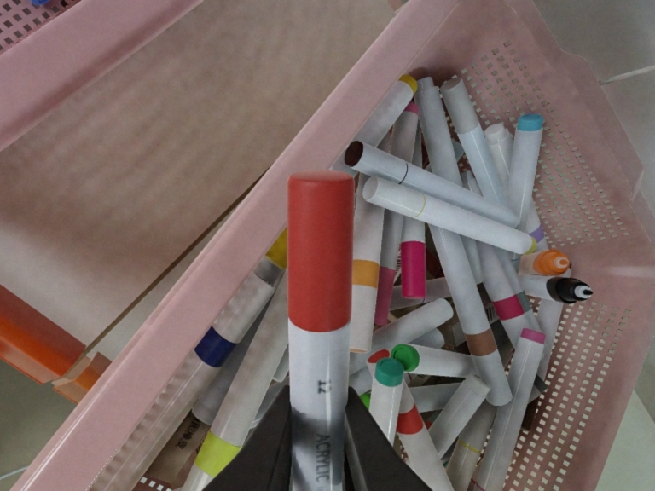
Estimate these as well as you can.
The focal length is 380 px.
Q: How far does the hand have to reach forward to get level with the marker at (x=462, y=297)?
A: 11.1 centimeters.
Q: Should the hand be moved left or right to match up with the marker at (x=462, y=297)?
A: Right.
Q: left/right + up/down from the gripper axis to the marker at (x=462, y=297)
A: Right by 8.4 centimeters / down by 3.0 centimeters.
